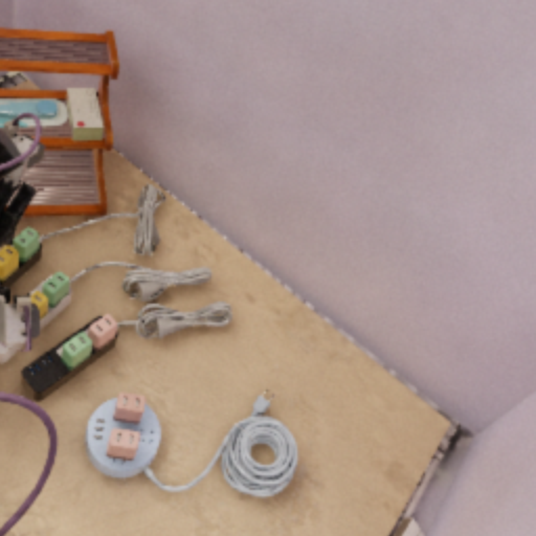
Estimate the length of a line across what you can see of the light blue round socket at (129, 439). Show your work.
True span ≈ 10.8 cm
Opposite edges: (85, 432), (159, 445)
Apparent span = √((159 - 85)² + (445 - 432)²) = 75 px
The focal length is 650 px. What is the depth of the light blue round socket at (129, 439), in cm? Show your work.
Depth = focal length × true span / apparent span = 650 × 10.8 / 75 = 93.6 cm
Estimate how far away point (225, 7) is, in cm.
102.6
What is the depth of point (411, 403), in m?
1.136
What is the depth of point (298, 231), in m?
1.168
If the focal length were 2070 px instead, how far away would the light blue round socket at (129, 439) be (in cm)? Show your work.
Depth = focal length × true span / apparent span = 2070 × 10.8 / 75 = 298.1 cm
